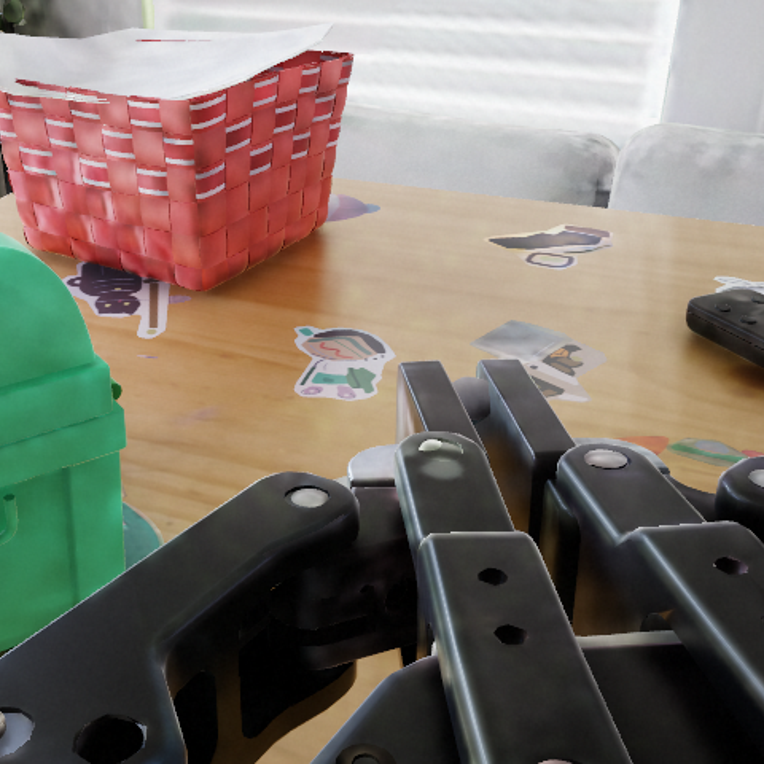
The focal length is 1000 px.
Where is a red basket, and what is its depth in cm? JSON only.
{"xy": [118, 204], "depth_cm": 44.9}
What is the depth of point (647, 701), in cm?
8.9
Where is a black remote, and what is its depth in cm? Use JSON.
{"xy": [755, 338], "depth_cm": 37.5}
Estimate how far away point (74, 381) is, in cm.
22.3
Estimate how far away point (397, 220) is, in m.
0.537
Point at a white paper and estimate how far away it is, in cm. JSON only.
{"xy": [180, 75], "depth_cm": 46.1}
